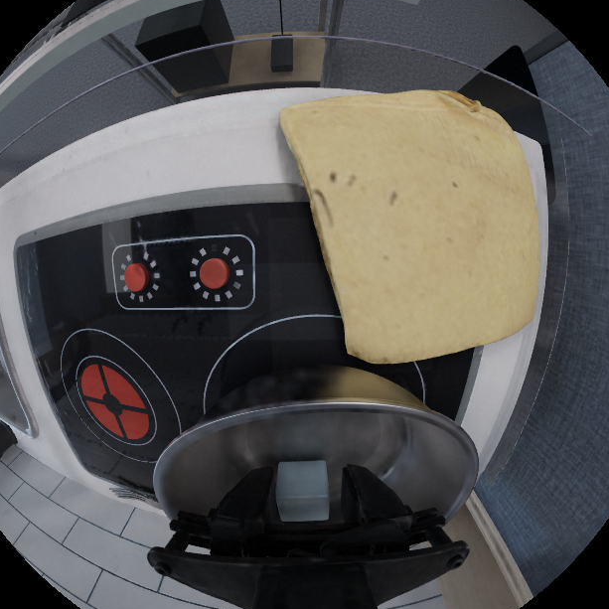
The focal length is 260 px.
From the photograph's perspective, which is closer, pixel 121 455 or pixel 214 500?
pixel 214 500

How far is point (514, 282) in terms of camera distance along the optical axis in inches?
3.39

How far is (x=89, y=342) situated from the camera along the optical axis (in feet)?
0.335

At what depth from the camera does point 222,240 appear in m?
0.093

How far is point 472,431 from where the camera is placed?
123 mm

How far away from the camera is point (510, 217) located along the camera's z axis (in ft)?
0.257

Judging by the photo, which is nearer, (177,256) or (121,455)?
(177,256)

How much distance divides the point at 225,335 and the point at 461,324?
96 millimetres

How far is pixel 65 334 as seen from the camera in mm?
101

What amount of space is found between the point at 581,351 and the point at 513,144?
17.2 centimetres

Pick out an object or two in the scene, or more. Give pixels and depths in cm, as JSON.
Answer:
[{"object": "grey cube", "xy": [312, 489], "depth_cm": 9.6}, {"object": "yellow cloth", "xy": [394, 180], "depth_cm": 8.0}]

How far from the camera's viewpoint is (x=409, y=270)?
0.285 ft

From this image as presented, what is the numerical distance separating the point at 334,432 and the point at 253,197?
10.8 cm

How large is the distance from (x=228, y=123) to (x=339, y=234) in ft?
0.216

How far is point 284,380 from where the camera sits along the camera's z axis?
74mm

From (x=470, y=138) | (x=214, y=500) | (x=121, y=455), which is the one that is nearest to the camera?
(x=470, y=138)

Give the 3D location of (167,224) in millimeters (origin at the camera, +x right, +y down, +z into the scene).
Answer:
(-55, -32, 90)

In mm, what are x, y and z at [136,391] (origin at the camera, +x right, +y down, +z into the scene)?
(-86, 45, 109)
